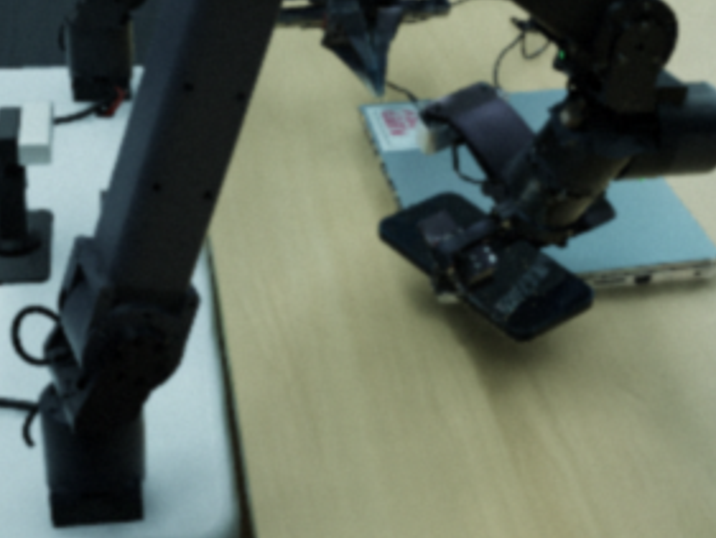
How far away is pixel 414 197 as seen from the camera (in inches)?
48.36

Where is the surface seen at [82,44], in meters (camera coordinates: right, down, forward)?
(-0.254, -0.207, 1.402)

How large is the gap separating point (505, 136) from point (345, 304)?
19.3cm

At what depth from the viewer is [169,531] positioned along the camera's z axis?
92.2cm

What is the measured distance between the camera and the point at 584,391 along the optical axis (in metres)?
1.035

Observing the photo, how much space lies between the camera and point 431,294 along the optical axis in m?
1.142

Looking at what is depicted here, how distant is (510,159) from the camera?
3.315 ft

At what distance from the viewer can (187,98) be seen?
0.802 meters

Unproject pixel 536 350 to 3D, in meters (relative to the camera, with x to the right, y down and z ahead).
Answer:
(0.128, 0.059, 1.078)

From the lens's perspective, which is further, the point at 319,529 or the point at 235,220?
the point at 235,220

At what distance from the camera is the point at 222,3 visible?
78.2 cm

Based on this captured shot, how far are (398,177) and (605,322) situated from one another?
0.793ft

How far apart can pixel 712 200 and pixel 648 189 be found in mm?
70

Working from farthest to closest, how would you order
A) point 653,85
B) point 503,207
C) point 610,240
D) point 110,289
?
point 610,240
point 503,207
point 653,85
point 110,289

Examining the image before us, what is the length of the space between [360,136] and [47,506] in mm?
544

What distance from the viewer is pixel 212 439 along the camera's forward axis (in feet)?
3.298

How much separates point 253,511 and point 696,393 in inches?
12.64

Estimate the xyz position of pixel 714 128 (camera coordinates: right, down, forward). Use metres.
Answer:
(0.229, -0.090, 0.952)

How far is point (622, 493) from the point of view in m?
0.942

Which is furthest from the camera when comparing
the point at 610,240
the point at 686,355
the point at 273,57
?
the point at 273,57

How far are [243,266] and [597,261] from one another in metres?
0.274

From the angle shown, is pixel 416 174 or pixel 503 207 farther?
pixel 416 174

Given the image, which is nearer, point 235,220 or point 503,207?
point 503,207
